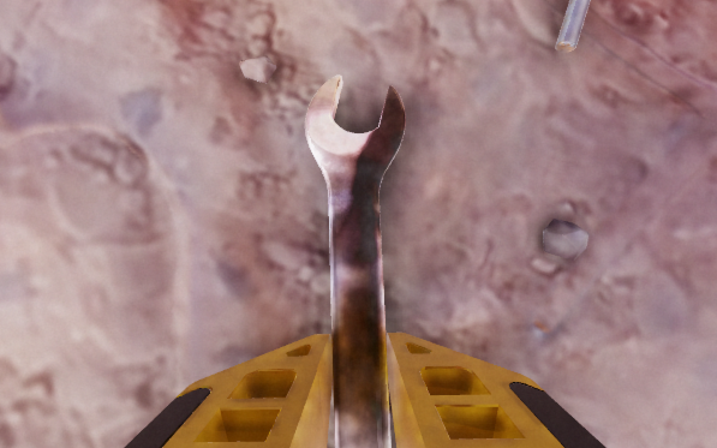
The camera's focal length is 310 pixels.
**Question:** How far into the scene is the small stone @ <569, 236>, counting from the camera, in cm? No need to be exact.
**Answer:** about 10 cm

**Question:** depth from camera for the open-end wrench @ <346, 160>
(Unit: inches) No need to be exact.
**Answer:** about 3 in

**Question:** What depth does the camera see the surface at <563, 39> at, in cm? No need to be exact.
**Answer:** about 9 cm

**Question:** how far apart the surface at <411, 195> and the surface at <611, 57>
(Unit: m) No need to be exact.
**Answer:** about 0.08 m

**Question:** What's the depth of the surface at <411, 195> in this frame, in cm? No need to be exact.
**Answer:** about 10 cm

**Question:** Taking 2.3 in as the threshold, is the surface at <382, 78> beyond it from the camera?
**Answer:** yes

